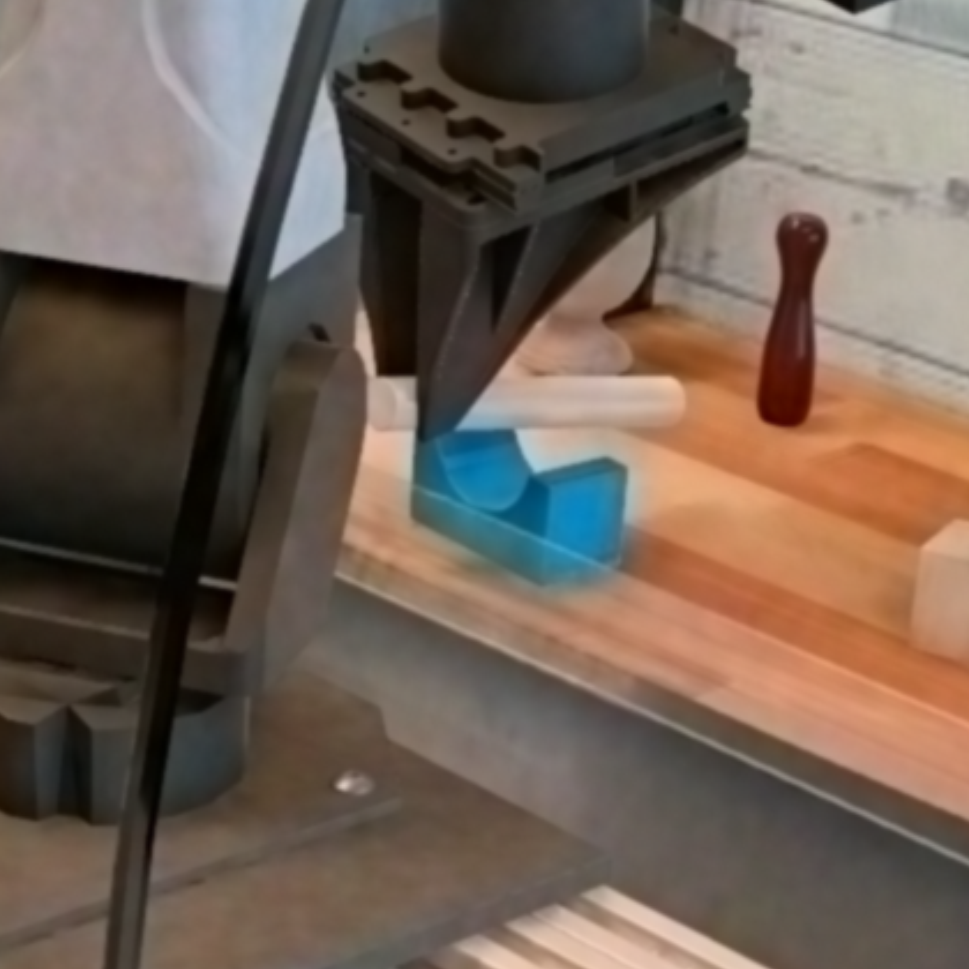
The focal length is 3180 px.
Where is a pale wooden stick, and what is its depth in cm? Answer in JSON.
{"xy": [601, 402], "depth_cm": 93.2}
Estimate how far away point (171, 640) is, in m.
0.350
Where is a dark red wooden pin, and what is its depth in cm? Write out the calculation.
Location: (780, 358)
Edge pixels: (781, 426), (801, 212)
Span in pixels = sqrt((801 - 781)^2 + (426 - 212)^2) = 215 px
Physical span: about 7.1 cm
Depth = focal length * physical span / span in pixels = 3180 * 7.1 / 215 = 105.0 cm
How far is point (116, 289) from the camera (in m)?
0.597
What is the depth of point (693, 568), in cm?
92.9
